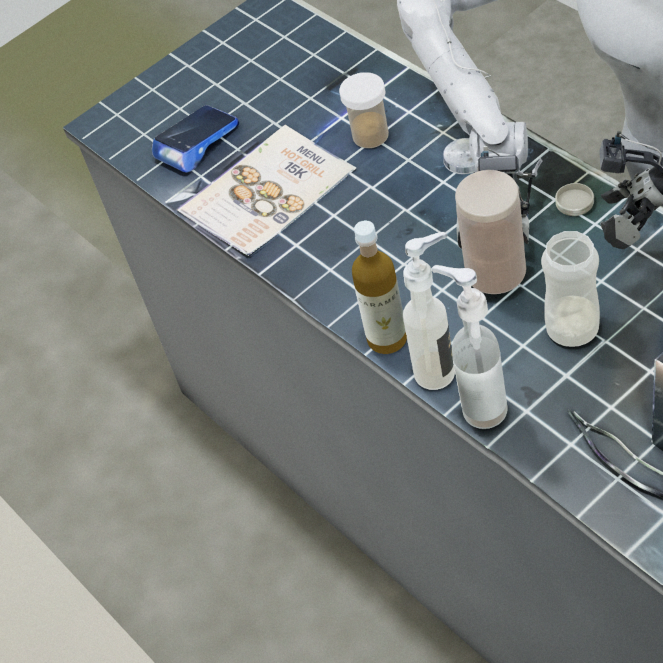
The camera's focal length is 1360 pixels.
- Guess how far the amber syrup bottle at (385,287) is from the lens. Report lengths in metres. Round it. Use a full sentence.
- The camera sees the amber syrup bottle at (385,287) at a depth of 2.3 meters.
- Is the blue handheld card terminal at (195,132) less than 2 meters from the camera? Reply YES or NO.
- NO
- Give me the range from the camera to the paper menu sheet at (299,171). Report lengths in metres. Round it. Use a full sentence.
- The paper menu sheet at (299,171) lies at roughly 2.7 meters from the camera.
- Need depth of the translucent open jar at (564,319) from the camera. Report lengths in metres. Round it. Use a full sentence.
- From where the picture was taken, the translucent open jar at (564,319) is about 2.3 meters away.
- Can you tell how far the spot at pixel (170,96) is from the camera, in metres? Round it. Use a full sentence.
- The estimated depth of the spot at pixel (170,96) from the camera is 3.0 meters.
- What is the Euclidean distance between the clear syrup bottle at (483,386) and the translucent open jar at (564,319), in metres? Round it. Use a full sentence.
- A string stretched from the clear syrup bottle at (483,386) to the translucent open jar at (564,319) would measure 0.2 meters.
